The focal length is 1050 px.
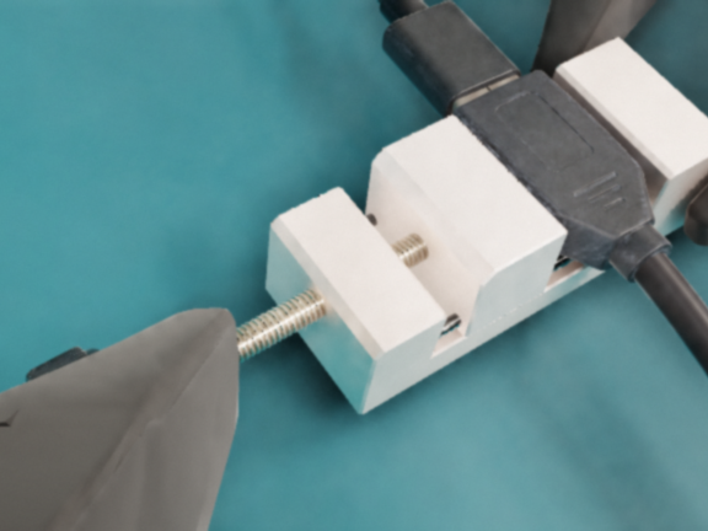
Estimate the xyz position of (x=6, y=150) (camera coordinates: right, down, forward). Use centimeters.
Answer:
(-5.8, -1.9, 17.6)

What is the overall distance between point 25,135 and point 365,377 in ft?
0.26

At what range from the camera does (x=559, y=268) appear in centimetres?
15.2

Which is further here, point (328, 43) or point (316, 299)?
point (328, 43)

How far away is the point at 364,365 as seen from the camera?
0.441 feet

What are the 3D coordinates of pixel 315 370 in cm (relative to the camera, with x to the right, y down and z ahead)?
(-0.6, 1.6, 15.6)

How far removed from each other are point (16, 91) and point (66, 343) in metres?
0.05

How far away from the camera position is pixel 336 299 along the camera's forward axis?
13.4 cm

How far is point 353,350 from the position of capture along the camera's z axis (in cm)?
13.5

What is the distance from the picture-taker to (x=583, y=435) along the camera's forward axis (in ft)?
0.50

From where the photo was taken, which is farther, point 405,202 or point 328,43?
point 328,43

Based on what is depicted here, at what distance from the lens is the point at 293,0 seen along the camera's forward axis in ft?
0.65

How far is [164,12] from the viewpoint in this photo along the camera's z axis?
196 millimetres

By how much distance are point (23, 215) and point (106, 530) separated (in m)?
0.13

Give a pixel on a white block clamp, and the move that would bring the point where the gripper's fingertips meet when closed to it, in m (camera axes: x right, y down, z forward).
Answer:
(456, 214), offset (0.004, -0.014, 0.061)

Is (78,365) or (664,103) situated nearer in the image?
(78,365)

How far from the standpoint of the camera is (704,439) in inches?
6.02

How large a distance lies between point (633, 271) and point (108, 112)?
9.3 centimetres
